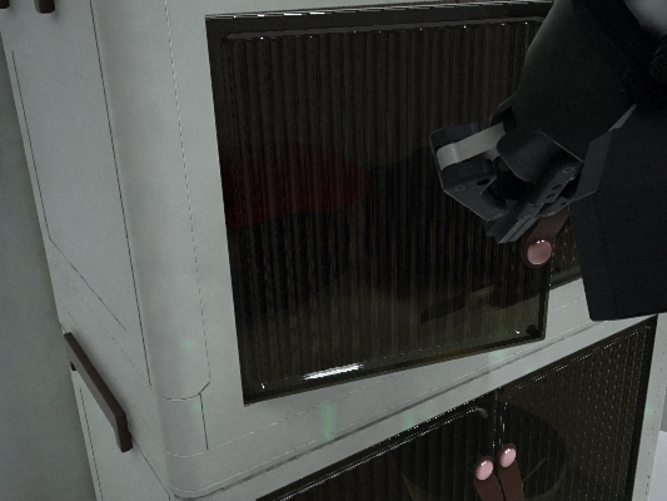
Operator: From this vantage point, how far off is the point at (x=110, y=486)?
Robot: The depth is 57.0 cm.
Operator: What distance is the point at (x=578, y=135) from the camera at?
Robot: The camera is 24.6 cm from the point at (x=578, y=135).
Operator: Tell me the distance from the viewpoint to the point at (x=169, y=72).
Robot: 30.7 cm, roughly.
Operator: Does the point at (x=133, y=100) sit beyond the 20 cm mark from the camera?
Robot: Yep
Operator: How far is the point at (x=253, y=471) from where the picture was taken?
Robot: Looks like 40.0 cm.
Operator: Quick sanity check: the point at (x=273, y=400) more than 80 cm out from the camera?
Robot: Nope
Operator: depth from camera for the point at (x=93, y=68)
Robot: 32.0 cm from the camera.
